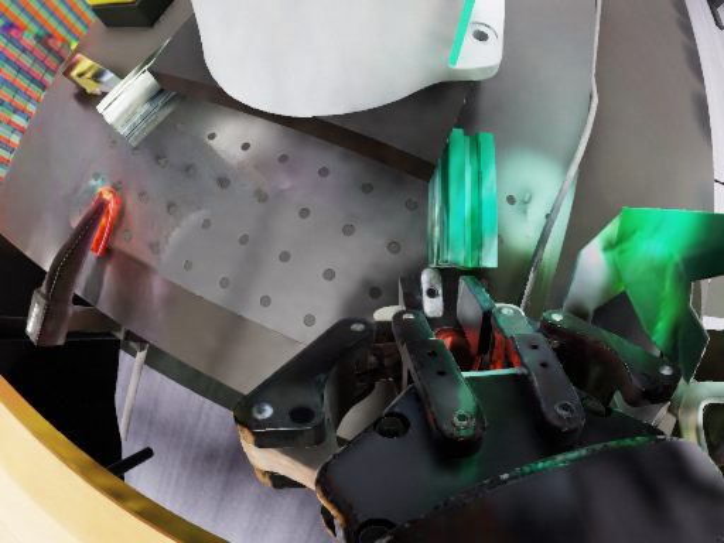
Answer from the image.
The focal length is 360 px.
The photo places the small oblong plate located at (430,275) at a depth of 0.179 meters.
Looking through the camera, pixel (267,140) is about 0.197 meters away.
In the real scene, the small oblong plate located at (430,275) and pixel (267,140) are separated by 0.120 meters, point to point.
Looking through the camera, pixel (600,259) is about 0.192 meters away.
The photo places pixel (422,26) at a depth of 0.114 meters.
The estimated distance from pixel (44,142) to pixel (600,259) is 0.446 meters.
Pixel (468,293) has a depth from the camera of 0.152 meters.
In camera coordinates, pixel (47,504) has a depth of 0.161 meters.
